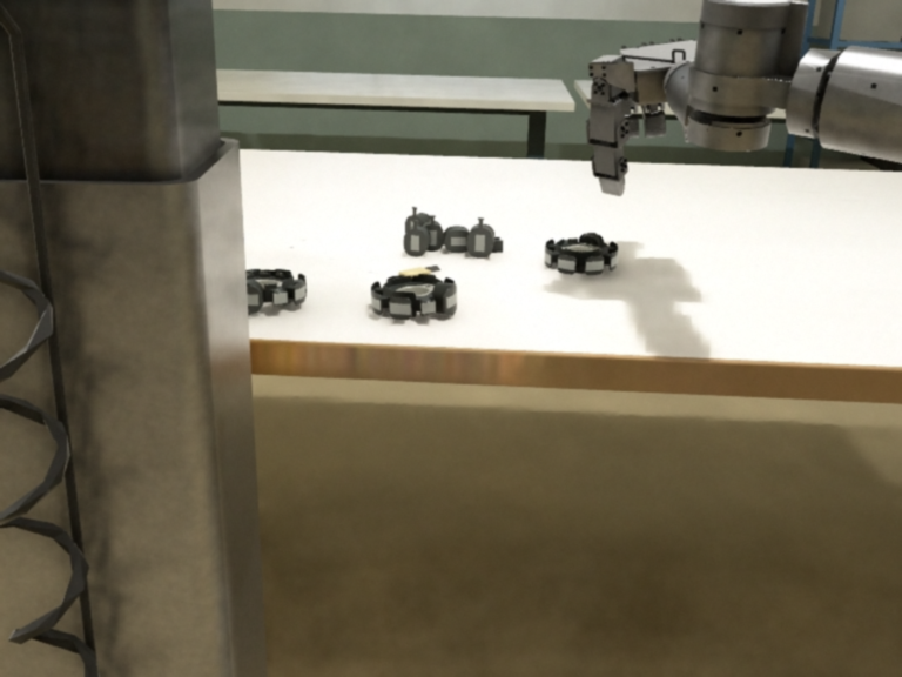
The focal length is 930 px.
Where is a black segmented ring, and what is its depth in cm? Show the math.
Location: (437, 296)
Edge pixels: (371, 299), (456, 294)
Size in pixels = sqrt((456 - 371)**2 + (299 - 294)**2) = 85 px
True size ~ 8.2 cm
Distance = focal length * true size / size in pixels = 930 * 8.2 / 85 = 89.7 cm
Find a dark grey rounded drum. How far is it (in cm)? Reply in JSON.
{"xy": [418, 234], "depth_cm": 107.9}
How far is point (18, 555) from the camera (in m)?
0.467
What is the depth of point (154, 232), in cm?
41.2
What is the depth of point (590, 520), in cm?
210.3
